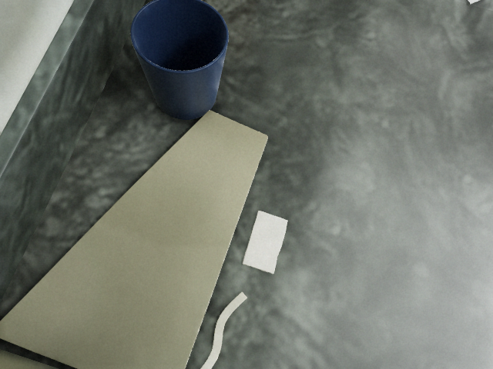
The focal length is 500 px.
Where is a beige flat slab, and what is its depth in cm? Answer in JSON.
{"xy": [192, 201], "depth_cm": 50.1}
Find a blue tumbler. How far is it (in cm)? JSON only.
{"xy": [176, 28], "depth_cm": 50.1}
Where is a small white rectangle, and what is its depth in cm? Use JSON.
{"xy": [270, 231], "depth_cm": 50.0}
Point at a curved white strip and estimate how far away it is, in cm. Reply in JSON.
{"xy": [219, 342], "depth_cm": 46.0}
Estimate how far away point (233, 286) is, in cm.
48.2
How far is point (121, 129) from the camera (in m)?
0.54
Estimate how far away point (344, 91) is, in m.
0.56
